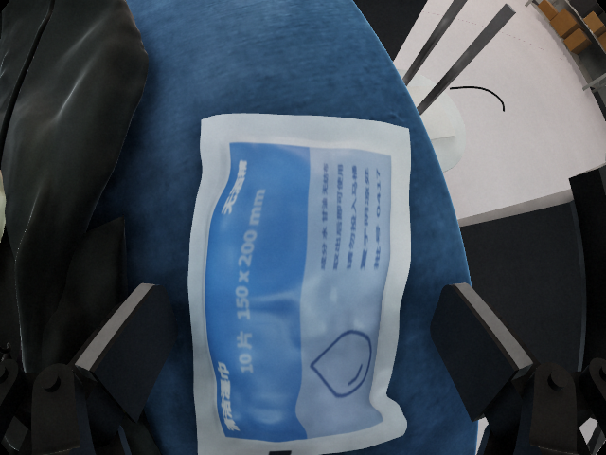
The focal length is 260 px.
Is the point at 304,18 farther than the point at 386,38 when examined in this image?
No

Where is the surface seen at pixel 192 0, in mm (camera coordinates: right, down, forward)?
(-64, -132, 97)

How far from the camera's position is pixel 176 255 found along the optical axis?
8.1 cm

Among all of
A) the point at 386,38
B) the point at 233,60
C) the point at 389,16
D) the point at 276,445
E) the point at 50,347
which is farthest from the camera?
the point at 386,38

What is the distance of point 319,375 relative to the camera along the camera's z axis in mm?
71

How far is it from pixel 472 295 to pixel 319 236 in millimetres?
48

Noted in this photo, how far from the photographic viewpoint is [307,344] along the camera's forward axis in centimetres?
7.1

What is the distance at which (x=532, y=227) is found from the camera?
14.2 centimetres

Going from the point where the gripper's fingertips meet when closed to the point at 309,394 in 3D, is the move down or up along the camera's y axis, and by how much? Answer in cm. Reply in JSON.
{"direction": "down", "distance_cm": 3.0}

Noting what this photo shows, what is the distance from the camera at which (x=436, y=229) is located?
0.090m

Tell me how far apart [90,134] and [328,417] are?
115mm

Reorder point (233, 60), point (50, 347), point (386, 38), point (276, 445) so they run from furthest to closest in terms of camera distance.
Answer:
1. point (386, 38)
2. point (233, 60)
3. point (276, 445)
4. point (50, 347)

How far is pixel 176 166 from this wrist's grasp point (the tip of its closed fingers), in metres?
0.067

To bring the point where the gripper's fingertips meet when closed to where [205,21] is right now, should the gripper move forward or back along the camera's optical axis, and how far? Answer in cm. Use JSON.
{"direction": "forward", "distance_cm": 1.8}

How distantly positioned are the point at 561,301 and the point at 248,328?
218mm

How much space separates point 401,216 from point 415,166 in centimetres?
2.3

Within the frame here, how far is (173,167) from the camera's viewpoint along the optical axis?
85mm

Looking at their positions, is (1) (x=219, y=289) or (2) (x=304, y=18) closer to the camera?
(1) (x=219, y=289)

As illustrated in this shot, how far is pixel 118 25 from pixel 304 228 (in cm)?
11.2

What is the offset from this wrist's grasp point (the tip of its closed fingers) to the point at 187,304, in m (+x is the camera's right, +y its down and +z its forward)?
(-0.040, 0.003, 0.002)

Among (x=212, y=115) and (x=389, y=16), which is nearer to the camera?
(x=212, y=115)

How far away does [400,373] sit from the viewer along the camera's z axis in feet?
0.269

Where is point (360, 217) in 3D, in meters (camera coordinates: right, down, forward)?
(0.018, -0.003, 0.079)

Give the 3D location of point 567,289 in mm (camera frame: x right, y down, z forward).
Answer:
(193, 45, 110)

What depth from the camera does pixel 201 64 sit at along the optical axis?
3.59 inches

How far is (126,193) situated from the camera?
8.2cm

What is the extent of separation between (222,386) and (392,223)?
0.080 meters
